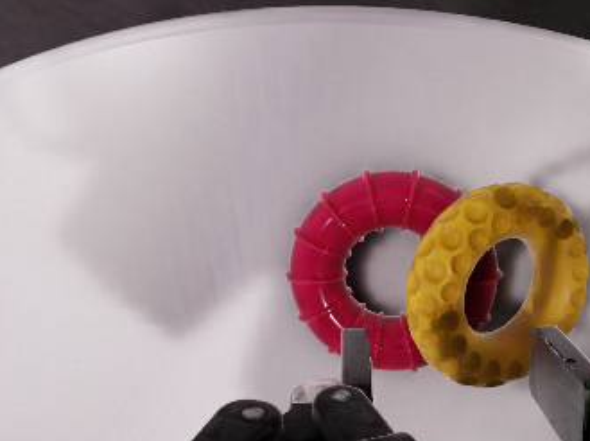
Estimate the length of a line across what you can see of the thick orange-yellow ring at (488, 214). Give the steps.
Actual size ≈ 8.5 cm
Edge pixels: (423, 356), (570, 209)
Size in pixels = √((570 − 423)² + (356 − 209)²) = 208 px
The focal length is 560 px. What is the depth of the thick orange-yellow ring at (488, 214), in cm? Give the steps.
Distance = focal length × actual size / size in pixels = 560 × 8.5 / 208 = 22.9 cm
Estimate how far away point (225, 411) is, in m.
0.116
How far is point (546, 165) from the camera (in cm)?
25.2
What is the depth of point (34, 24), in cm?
131.2
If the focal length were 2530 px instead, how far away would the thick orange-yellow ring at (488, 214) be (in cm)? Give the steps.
Distance = focal length × actual size / size in pixels = 2530 × 8.5 / 208 = 103.4 cm
